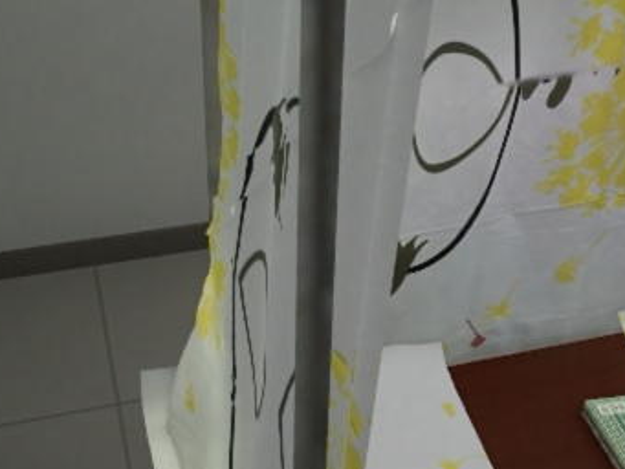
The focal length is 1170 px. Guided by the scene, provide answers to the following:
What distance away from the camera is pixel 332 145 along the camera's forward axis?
1.999 ft

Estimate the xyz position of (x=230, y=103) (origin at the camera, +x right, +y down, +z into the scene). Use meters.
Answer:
(-0.084, -0.135, 1.206)

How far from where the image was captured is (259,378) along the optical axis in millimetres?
1149

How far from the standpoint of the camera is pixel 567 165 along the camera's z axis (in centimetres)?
157.1

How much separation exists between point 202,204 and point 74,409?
24.97 inches

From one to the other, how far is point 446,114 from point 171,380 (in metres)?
0.528

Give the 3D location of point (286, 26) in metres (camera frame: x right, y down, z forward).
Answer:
(-0.020, -0.160, 0.895)

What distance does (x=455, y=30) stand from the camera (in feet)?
4.498

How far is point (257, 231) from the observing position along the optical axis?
1117mm

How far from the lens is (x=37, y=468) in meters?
2.551

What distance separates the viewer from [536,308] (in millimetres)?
1733

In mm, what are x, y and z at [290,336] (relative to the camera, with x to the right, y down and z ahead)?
(-18, 85, 994)

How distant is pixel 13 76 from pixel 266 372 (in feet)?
5.839

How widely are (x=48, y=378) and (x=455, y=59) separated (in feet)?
5.414

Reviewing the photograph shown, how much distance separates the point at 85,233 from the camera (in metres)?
2.997

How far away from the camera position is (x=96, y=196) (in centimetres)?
293.4

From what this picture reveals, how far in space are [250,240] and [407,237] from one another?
0.457m
